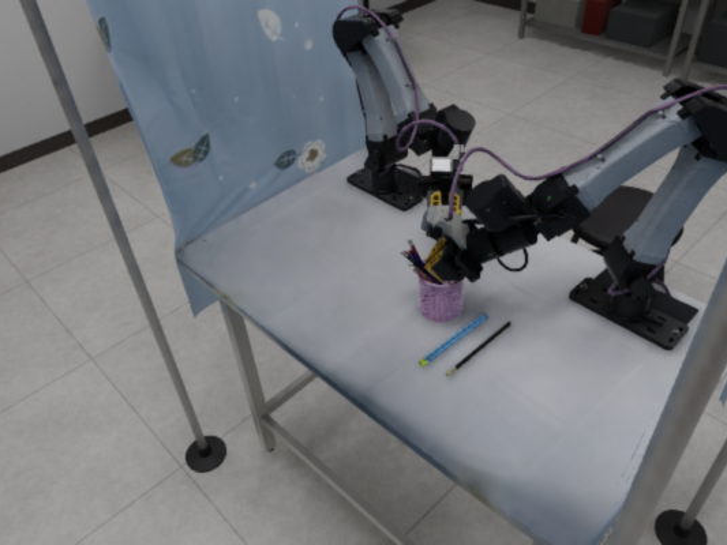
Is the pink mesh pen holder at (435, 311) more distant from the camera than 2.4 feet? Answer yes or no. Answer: yes
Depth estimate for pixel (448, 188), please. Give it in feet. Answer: Approximately 3.8 feet.
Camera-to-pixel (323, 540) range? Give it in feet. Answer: The depth is 5.2 feet.
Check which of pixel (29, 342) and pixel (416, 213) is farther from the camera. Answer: Pixel (29, 342) is further.
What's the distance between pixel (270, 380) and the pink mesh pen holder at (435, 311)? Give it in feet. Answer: They're about 3.3 feet apart.
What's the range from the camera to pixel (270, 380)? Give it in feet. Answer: Estimated at 6.6 feet.
